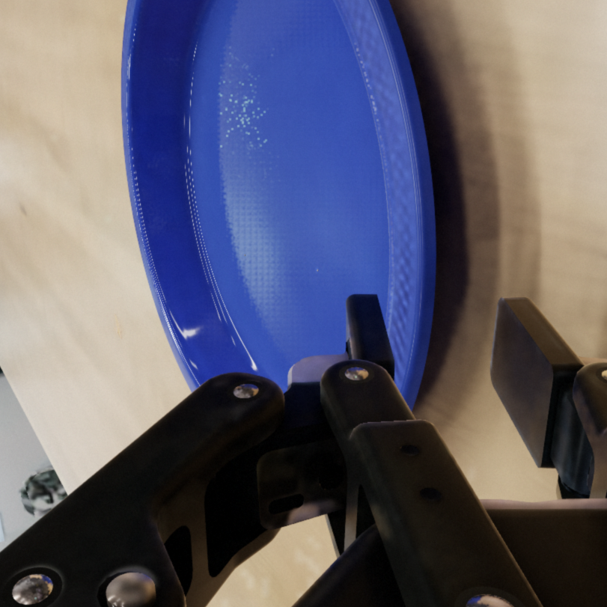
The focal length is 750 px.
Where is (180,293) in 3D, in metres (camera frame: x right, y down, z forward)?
(-0.058, -0.005, 0.353)

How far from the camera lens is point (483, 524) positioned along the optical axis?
0.083 m

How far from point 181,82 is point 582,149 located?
0.213 m

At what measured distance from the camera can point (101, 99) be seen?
45.2 cm

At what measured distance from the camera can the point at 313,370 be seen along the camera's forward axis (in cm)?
13.7

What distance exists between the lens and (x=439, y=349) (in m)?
0.222

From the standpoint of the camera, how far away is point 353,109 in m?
0.232

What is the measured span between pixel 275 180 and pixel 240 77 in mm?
44

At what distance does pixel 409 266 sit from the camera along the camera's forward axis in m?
0.186

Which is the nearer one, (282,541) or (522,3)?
(522,3)

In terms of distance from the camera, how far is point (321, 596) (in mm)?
83

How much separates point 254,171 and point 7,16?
432mm

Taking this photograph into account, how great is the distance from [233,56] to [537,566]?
0.249 m

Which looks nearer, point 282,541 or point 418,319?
point 418,319

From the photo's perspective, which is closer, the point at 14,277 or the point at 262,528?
the point at 262,528

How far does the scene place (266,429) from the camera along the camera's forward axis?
0.376 ft

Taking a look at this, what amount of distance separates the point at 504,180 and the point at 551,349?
61 mm

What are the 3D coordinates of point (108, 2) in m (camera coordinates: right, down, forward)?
(-0.105, -0.163, 0.406)

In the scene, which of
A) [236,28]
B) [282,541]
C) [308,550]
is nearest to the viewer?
[236,28]

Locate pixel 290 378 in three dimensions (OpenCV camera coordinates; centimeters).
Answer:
(-0.2, 1.4, 13.6)

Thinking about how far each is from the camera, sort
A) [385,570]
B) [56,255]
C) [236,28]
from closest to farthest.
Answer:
[385,570], [236,28], [56,255]

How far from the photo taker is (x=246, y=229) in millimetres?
314

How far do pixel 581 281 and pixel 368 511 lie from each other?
96 millimetres
